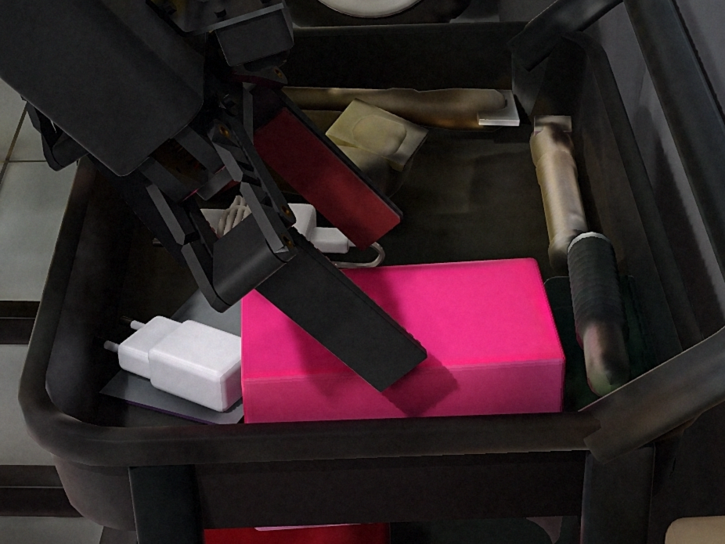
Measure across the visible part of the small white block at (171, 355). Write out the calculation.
Physical size ~ 3.2 cm
Endpoints: (159, 389), (184, 321)
Apparent size = sqrt((184 - 159)**2 + (389 - 321)**2) = 72 px
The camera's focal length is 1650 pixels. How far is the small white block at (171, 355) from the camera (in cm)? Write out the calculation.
Distance from the camera = focal length * physical size / apparent size = 1650 * 3.2 / 72 = 73.3 cm
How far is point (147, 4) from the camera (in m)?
0.548
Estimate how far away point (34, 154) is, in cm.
219.1
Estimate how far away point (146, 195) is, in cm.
74.8
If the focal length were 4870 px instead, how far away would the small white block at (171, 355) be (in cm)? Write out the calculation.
Distance from the camera = focal length * physical size / apparent size = 4870 * 3.2 / 72 = 216.4 cm
